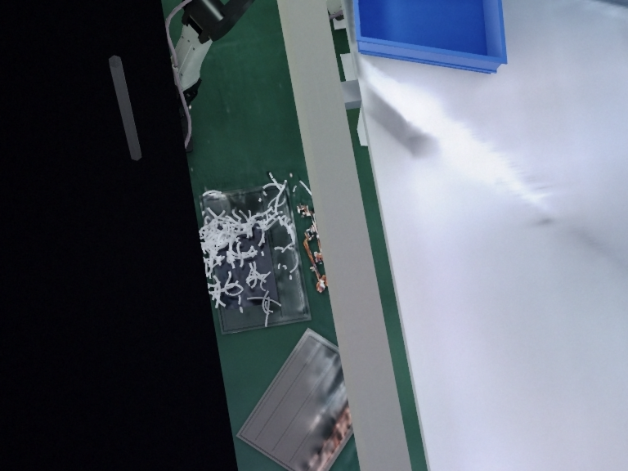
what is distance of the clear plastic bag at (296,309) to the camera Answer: About 4.04 m
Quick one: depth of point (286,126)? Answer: About 4.13 m
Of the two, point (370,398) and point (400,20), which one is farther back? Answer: Point (400,20)
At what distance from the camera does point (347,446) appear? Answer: About 3.98 m
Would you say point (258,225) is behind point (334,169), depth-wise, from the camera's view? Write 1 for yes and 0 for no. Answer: 1
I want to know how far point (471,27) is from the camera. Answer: About 3.71 m
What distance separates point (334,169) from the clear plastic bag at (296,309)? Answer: About 1.06 m
